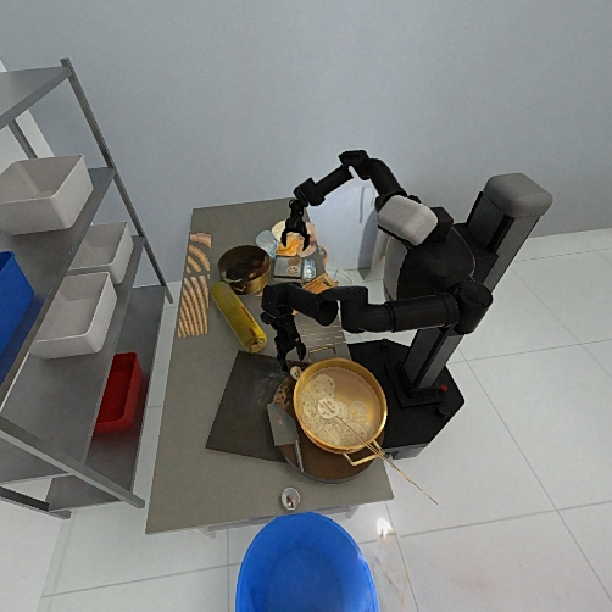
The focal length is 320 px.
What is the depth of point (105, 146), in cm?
172.5
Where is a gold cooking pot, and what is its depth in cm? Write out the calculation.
Position in the image: (368, 409)
Opposite edges: (318, 445), (368, 370)
Size in pixels = √((368 − 318)² + (445 − 370)²) = 90 px
Real size ≈ 30.9 cm
Distance from the camera = focal length × real size / size in pixels = 320 × 30.9 / 90 = 109.9 cm
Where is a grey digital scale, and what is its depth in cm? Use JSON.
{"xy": [307, 274], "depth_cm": 172.0}
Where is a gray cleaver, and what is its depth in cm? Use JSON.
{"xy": [285, 428], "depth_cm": 111.7}
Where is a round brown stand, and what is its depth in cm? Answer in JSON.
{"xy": [332, 473], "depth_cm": 101.5}
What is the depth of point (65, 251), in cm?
129.2
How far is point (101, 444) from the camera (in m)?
1.70
